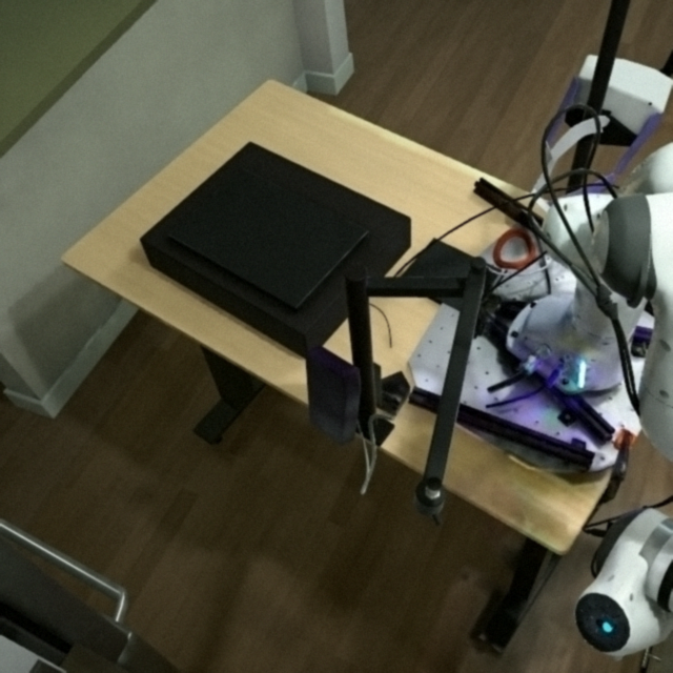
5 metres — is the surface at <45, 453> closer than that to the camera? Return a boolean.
True
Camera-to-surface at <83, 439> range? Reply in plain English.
The depth of the surface at <83, 439> is 2.50 metres.
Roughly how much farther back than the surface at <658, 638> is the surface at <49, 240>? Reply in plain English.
The front-to-back separation from the surface at <658, 638> back to the surface at <49, 240> is 1.30 metres.
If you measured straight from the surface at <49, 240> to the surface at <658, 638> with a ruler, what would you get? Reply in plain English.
Straight-line distance, the surface at <49, 240> to the surface at <658, 638>: 1.92 metres.
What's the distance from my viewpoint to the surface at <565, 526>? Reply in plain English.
The distance from the camera to the surface at <565, 526> comes out to 1.28 metres.
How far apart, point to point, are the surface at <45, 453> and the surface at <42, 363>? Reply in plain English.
The distance from the surface at <45, 453> to the surface at <42, 363> is 0.30 metres.
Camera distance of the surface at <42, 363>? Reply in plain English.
The camera sees the surface at <42, 363> at a depth of 2.43 metres.
